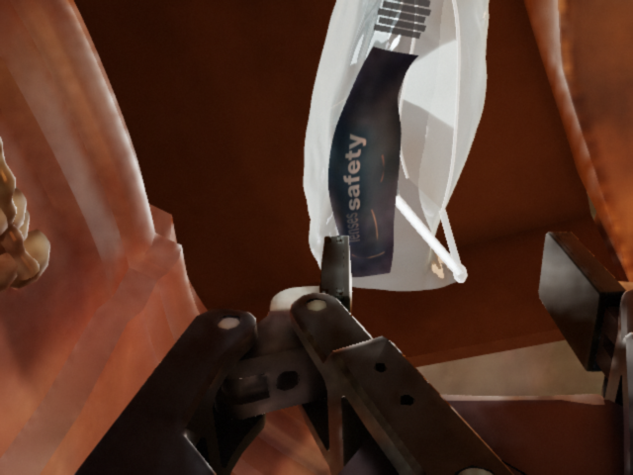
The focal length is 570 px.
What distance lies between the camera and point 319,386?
12.5 cm

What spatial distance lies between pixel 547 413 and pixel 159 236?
13.4 centimetres

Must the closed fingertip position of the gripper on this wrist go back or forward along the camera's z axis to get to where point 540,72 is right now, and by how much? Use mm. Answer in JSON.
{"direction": "forward", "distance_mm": 78}

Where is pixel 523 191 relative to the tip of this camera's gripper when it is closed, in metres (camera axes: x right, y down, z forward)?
(0.067, -0.030, 0.117)

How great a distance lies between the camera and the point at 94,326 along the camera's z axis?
0.162m

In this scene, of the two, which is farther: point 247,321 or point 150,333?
point 150,333

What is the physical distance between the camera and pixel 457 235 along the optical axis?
30.9 centimetres

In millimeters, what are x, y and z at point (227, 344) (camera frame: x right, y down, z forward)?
(-17, 21, 111)

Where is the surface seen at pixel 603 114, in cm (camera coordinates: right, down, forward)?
(8.8, -3.8, 17.5)

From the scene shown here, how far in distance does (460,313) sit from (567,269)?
134mm

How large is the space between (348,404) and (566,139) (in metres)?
0.215

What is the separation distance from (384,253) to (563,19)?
4.69 inches

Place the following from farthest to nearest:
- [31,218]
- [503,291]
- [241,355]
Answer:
[503,291]
[31,218]
[241,355]

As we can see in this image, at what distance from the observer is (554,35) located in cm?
17.3

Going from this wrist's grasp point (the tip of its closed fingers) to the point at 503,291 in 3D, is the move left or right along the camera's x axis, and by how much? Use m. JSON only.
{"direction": "right", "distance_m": 0.053}

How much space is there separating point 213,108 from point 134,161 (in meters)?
0.114

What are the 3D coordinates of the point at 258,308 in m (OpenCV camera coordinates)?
(-0.035, 0.043, 0.345)

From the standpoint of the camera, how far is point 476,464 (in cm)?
7.5

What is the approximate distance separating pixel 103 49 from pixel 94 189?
137 mm

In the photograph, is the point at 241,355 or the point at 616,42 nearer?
the point at 241,355

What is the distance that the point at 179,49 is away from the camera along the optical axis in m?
0.260

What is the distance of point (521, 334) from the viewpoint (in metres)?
0.253

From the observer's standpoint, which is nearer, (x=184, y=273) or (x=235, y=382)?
(x=235, y=382)

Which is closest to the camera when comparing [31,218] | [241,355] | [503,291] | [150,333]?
[241,355]

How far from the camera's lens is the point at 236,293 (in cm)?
35.4

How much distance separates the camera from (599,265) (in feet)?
0.459

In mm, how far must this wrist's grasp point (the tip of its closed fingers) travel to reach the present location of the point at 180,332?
92
